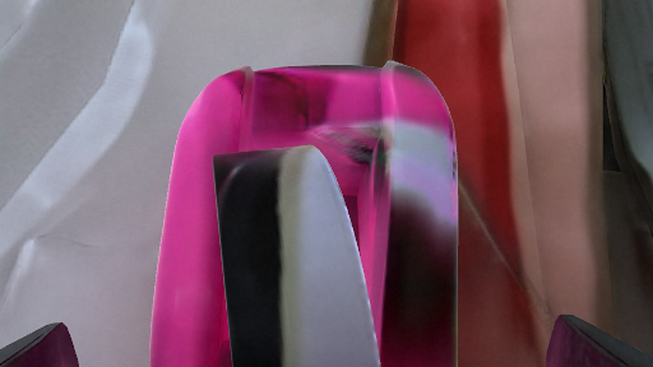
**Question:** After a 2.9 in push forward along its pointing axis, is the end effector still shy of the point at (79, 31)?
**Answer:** yes

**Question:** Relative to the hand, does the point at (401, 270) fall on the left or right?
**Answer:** right

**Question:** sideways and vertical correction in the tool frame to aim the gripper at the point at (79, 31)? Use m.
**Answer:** 0.103 m left, 0.039 m up

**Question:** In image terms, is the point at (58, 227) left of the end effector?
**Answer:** yes

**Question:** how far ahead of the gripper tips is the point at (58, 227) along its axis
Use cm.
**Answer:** about 9.3 cm

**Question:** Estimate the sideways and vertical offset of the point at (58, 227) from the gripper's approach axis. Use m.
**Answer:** 0.100 m left, 0.027 m down

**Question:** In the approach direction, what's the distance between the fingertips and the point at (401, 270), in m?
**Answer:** about 0.007 m

